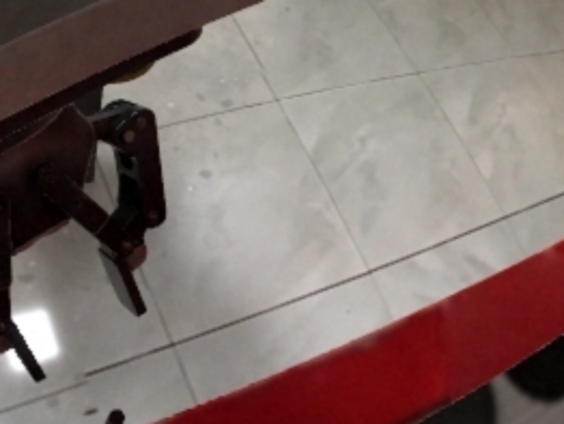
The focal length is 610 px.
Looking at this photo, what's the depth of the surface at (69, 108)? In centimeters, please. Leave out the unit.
23.9
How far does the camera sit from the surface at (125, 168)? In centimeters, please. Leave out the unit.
28.2
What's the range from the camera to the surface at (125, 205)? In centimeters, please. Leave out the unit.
29.0
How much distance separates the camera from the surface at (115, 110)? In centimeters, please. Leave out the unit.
26.7
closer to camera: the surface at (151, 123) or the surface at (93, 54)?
surface at (93, 54)
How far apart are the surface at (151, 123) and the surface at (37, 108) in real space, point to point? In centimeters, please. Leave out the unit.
11.2
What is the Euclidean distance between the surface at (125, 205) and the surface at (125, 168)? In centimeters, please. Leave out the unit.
1.9
